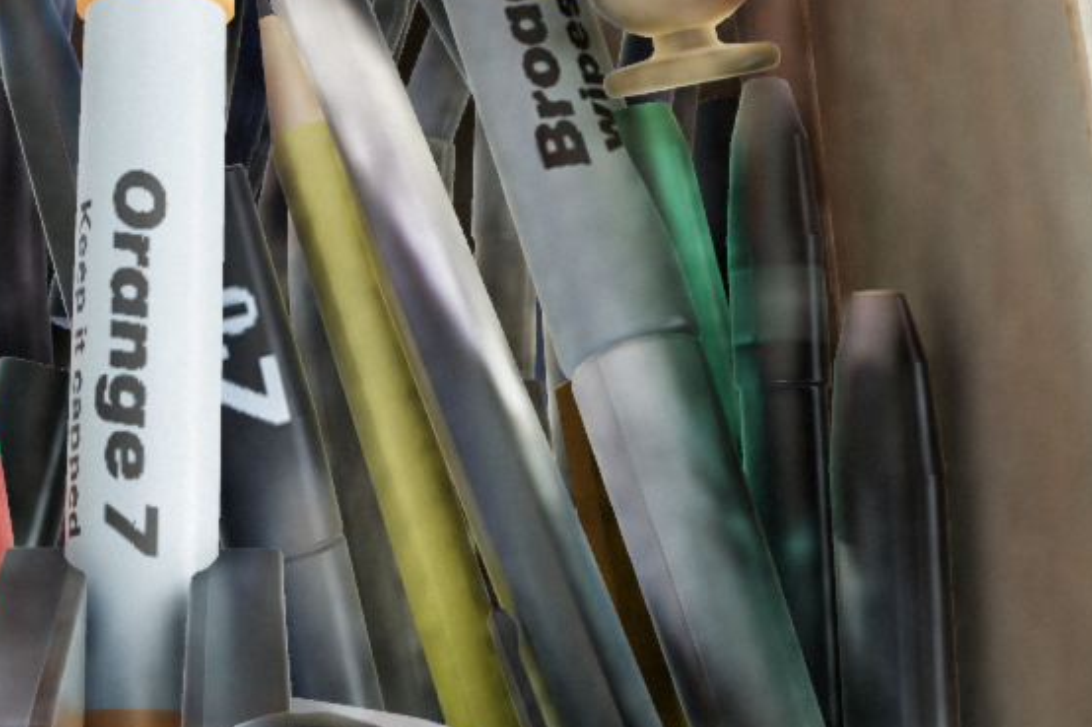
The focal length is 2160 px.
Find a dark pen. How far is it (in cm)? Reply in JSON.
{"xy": [872, 416], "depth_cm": 19.2}
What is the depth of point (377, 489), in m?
0.214
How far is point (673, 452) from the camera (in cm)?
19.7
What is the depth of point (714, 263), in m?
0.213
